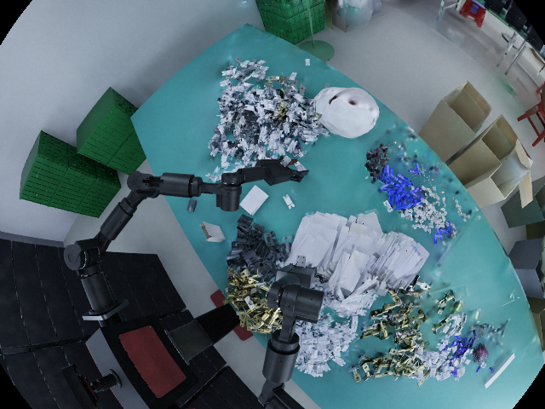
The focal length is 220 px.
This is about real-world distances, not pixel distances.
**What's the distance between pixel (134, 408) and pixel (282, 180)?**
36.4 inches

**How far is the white plastic bag at pixel (358, 106) from pixel (358, 129)?**
3.6 inches

**What is the Euclidean distance between pixel (71, 315) and pixel (150, 175)?**
39.2 inches

**Using depth, how far is pixel (175, 118) from pixel (367, 145)?**
43.9 inches

**I need the depth offset of pixel (282, 180) relative to pixel (150, 175), please.**
5.3 inches

**I need to know: is the white plastic bag at pixel (358, 106) nearer the camera than pixel (367, 145) is? Return a boolean.**
true

